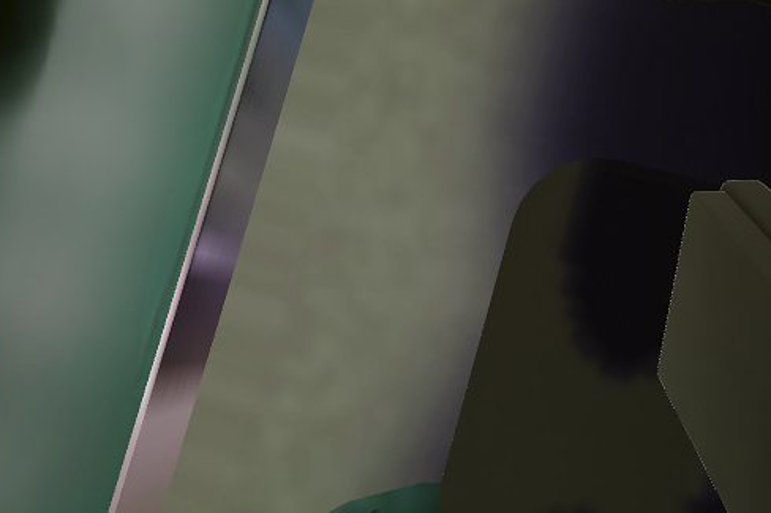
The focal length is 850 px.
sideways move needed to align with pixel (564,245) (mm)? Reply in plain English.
Measured left/right from the fingertips, pixel (564,245) sits 114 mm to the right.
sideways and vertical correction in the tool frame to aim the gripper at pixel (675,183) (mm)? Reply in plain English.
The sideways and vertical offset from the gripper's axis to pixel (675,183) is 175 mm to the right and 143 mm down.
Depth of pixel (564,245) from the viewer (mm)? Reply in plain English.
The range from the camera to pixel (564,245) is 469 mm.
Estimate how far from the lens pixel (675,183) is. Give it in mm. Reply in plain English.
Pixel (675,183) has a depth from the camera of 467 mm.
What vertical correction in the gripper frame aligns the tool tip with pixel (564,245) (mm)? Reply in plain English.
The gripper's vertical error to pixel (564,245), expressed in its own frame, is 174 mm down.
